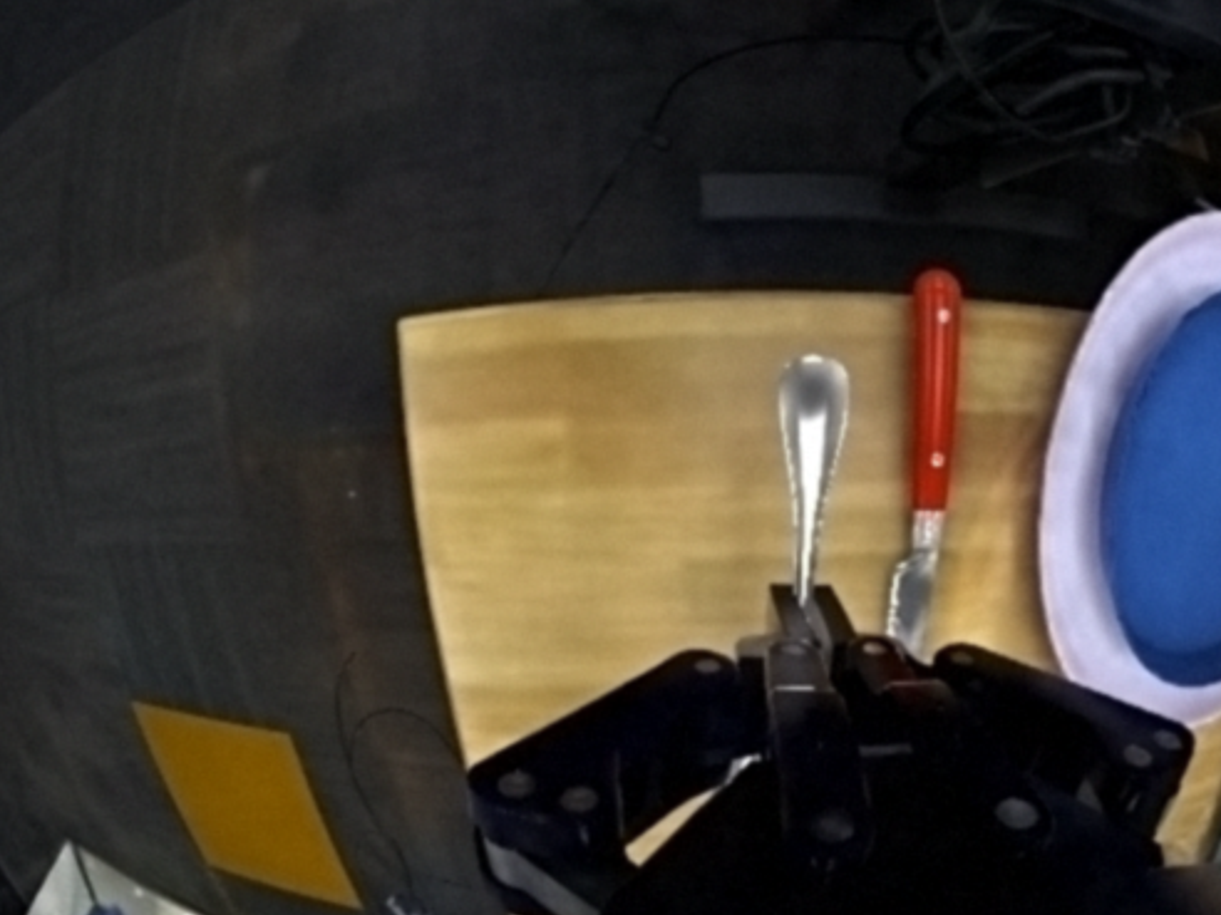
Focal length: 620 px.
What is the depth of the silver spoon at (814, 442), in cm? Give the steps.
Physical span ≈ 5.6 cm
Edge pixels: (814, 357), (814, 575)
Apparent span = 575 - 357 = 218 px
Depth = focal length × physical span / apparent span = 620 × 5.6 / 218 = 15.9 cm
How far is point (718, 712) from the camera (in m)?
0.12
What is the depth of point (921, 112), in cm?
22.8
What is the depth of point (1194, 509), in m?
0.21
